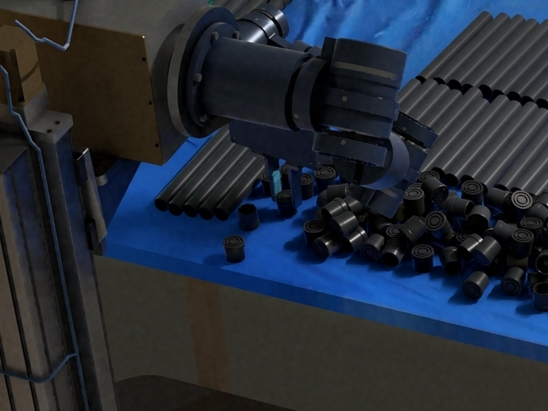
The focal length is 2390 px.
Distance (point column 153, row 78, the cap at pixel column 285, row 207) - 0.6 metres
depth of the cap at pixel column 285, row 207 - 3.6 metres
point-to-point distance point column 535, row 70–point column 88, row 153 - 1.0 metres
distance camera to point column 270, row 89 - 3.1 metres
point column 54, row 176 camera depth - 3.1 metres
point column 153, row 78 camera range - 3.1 metres
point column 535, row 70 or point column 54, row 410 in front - point column 54, row 410
